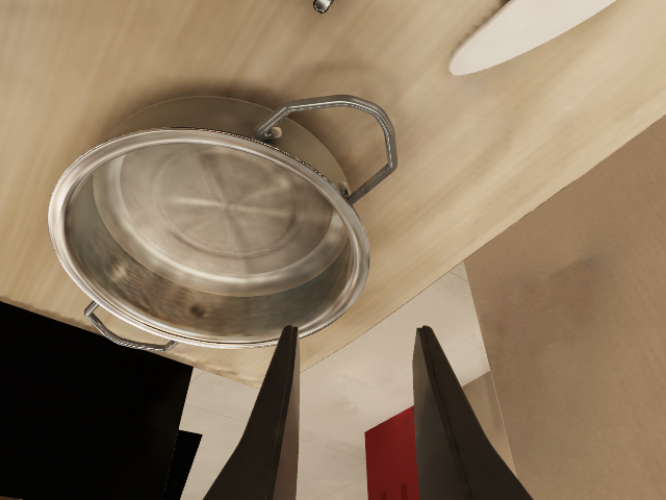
<question>Quick one: the silver metal pot at <251, 235> nearer the lens than the spot at pixel <208, 157>?
(A) No
(B) Yes</question>
<answer>A</answer>
<question>Find the distance between the silver metal pot at <251, 235> and the spot at pixel <208, 157>.
(A) 0.038 metres
(B) 0.010 metres
(C) 0.020 metres
(D) 0.005 metres</question>
<answer>A</answer>
<question>Please determine whether the spot at pixel <103, 258> is closer to the camera than the spot at pixel <152, 142>.
(A) No
(B) Yes</question>
<answer>A</answer>
